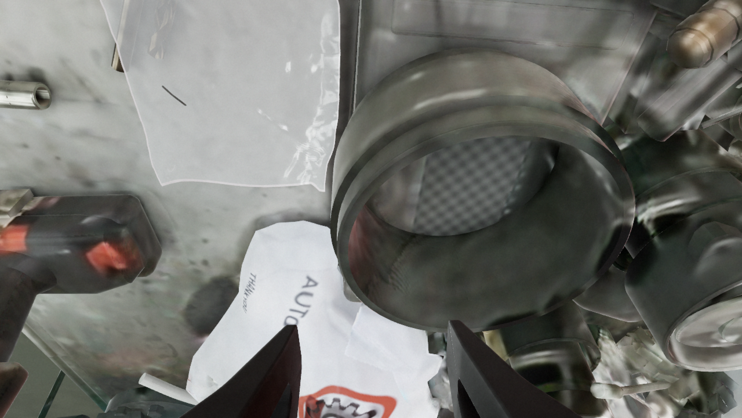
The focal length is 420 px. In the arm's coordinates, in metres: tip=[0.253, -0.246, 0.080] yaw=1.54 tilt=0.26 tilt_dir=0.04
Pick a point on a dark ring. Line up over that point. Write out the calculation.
Dark ring: at (452, 89)
Going straight down, the gripper lands at: (367, 191)
Error right in the image ≈ 0.031 m
Error up in the image ≈ 0.035 m
Image right, in the arm's axes = (cos(yaw), sin(yaw)) = (cos(1.54), sin(1.54)) = (0.031, 1.000)
Image up, in the arm's axes = (-sin(yaw), cos(yaw)) = (-1.000, 0.031)
Move = error right × image right + error up × image up = 0.031 × (0.031, 1.000) + 0.035 × (-1.000, 0.031) = (-0.034, 0.032) m
New position = tip + move = (0.253, -0.246) + (-0.034, 0.032) = (0.219, -0.214) m
Length of the move = √((-0.034)² + 0.032²) = 0.047 m
Lined up to begin with (within 0.02 m)? 0.047 ≥ 0.02, so no
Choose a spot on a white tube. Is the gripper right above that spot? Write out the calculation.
White tube: at (170, 391)
Going straight down, the gripper lands at: (367, 191)
Error right in the image ≈ -0.208 m
Error up in the image ≈ -0.315 m
Image right, in the arm's axes = (cos(yaw), sin(yaw)) = (cos(1.54), sin(1.54)) = (0.031, 1.000)
Image up, in the arm's axes = (-sin(yaw), cos(yaw)) = (-1.000, 0.031)
Move = error right × image right + error up × image up = -0.208 × (0.031, 1.000) + (-0.315) × (-1.000, 0.031) = (0.309, -0.218) m
New position = tip + move = (0.253, -0.246) + (0.309, -0.218) = (0.562, -0.464) m
Length of the move = √(0.309² + (-0.218)²) = 0.378 m
Lined up (within 0.02 m)? 0.378 ≥ 0.02, so no
